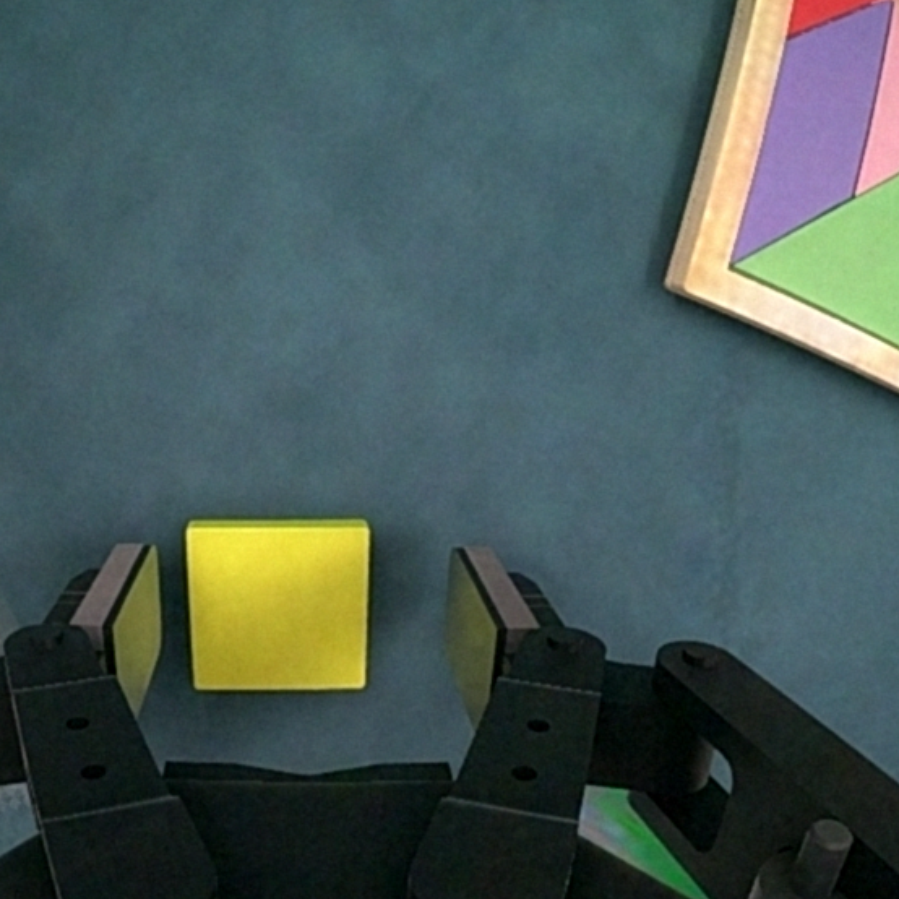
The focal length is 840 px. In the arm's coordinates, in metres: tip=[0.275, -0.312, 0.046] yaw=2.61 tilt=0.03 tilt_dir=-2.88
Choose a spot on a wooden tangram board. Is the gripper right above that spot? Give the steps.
Wooden tangram board: at (752, 62)
Where the gripper would land: (301, 578)
Error right in the image ≈ 0.087 m
Error up in the image ≈ 0.107 m
Image right, in the arm's axes = (cos(yaw), sin(yaw)) = (cos(2.61), sin(2.61)) = (-0.862, 0.507)
Image up, in the arm's axes = (-sin(yaw), cos(yaw)) = (-0.507, -0.862)
Move = error right × image right + error up × image up = 0.087 × (-0.862, 0.507) + 0.107 × (-0.507, -0.862) = (-0.129, -0.048) m
Goal = tip + move = (0.275, -0.312) + (-0.129, -0.048) = (0.146, -0.360) m
Length of the move = √((-0.129)² + (-0.048)²) = 0.138 m
Lined up (within 0.02 m)? 0.138 ≥ 0.02, so no
